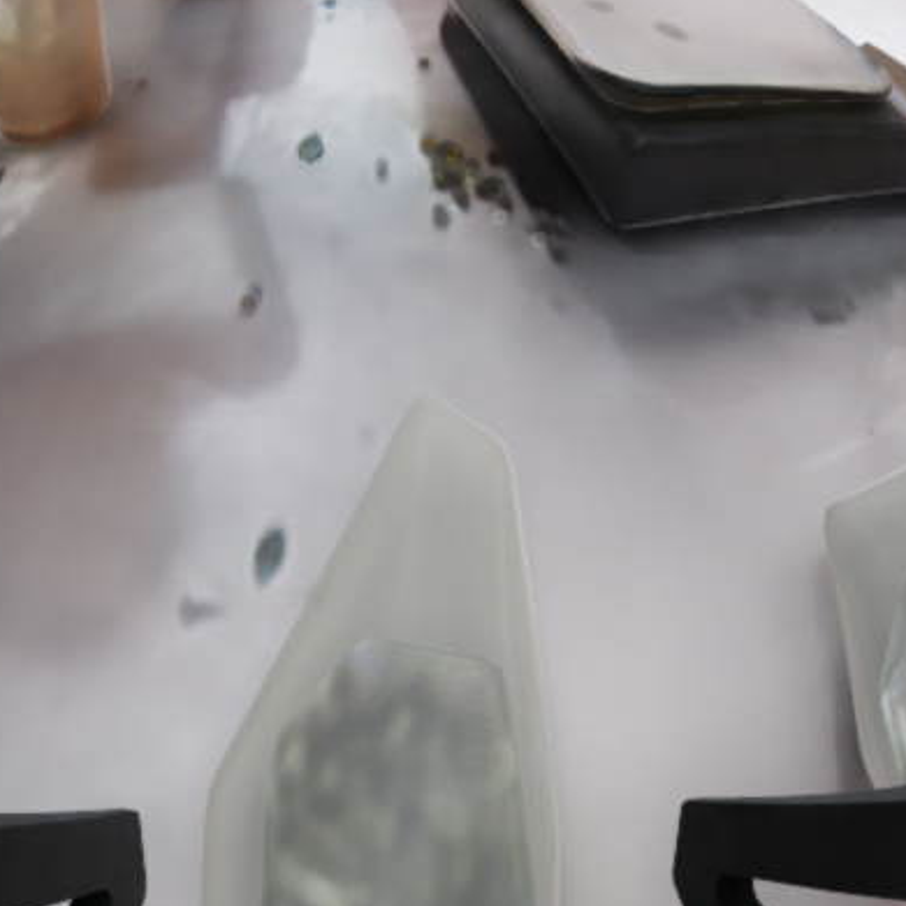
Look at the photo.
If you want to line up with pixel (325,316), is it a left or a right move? left
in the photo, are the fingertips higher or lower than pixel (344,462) Lower
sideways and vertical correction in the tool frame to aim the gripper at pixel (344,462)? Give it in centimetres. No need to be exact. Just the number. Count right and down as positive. [-1, -6]
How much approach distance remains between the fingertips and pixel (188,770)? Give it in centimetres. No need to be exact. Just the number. 4
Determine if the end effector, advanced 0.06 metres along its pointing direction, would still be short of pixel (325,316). Yes
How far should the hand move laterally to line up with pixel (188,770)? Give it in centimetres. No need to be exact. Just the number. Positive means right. -4
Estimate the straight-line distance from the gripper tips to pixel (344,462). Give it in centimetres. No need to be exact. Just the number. 10
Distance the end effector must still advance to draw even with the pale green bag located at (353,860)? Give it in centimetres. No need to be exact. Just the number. 1
